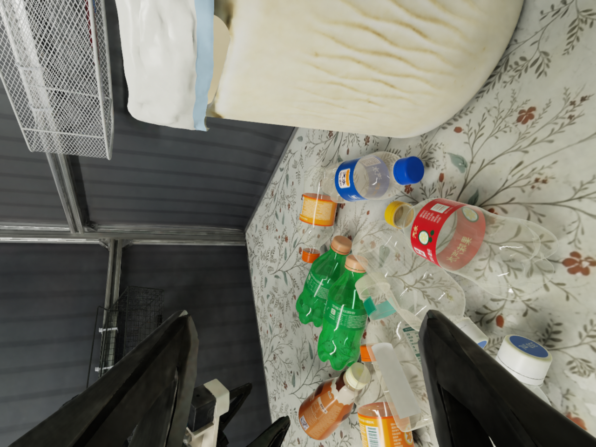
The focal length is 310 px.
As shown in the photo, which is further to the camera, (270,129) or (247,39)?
(270,129)

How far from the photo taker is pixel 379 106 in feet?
0.923

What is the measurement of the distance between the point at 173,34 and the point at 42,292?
0.865m

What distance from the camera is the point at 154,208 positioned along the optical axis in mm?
871

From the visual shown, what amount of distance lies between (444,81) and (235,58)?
186 millimetres

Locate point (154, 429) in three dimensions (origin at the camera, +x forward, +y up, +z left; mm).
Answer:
(84, -56, 39)

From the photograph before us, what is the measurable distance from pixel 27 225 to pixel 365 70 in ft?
3.114

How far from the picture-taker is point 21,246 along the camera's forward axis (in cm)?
80.6

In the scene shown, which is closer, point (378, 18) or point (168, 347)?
point (168, 347)

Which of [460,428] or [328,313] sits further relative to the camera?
[328,313]

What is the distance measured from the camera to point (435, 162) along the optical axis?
1.130 feet

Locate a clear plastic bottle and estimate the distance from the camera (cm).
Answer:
[485,241], 22.8 cm

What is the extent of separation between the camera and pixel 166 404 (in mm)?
88

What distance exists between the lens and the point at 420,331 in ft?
0.335

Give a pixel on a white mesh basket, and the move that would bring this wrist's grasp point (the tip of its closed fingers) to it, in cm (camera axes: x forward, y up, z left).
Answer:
[91,6], offset (23.5, 26.9, 22.7)

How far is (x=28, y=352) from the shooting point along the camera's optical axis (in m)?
0.697

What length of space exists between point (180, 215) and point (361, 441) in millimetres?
735

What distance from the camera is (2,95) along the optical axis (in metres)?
0.522

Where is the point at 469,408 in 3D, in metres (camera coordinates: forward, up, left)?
(0.069, -0.042, -0.039)
